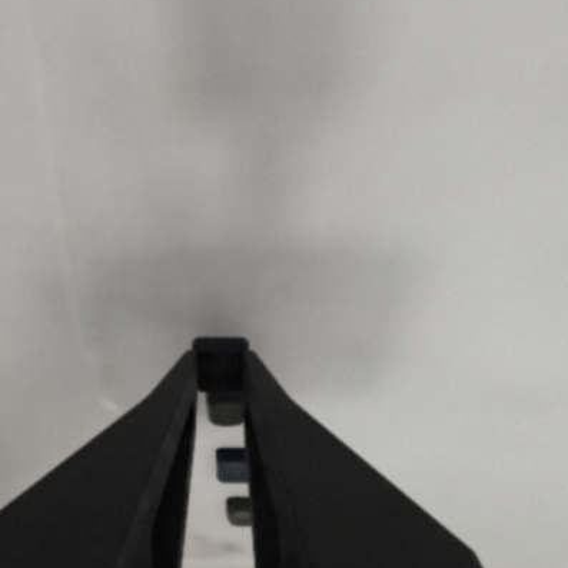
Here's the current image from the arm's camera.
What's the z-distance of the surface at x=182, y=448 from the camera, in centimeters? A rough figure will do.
9 centimeters
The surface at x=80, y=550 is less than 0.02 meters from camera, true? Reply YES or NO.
NO
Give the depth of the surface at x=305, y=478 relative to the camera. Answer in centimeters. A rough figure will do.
5 centimeters
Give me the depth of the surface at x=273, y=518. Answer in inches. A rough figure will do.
3 inches
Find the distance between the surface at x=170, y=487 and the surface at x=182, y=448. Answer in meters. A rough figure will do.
0.01 meters
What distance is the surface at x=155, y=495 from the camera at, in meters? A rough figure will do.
0.05 meters
